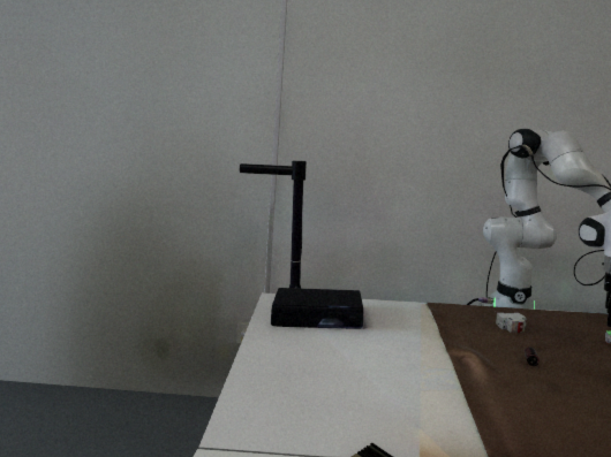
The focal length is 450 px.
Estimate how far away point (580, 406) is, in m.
0.947
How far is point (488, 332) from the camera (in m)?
1.319
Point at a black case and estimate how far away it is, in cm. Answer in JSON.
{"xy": [300, 305], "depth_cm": 131.0}
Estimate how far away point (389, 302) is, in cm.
154.9
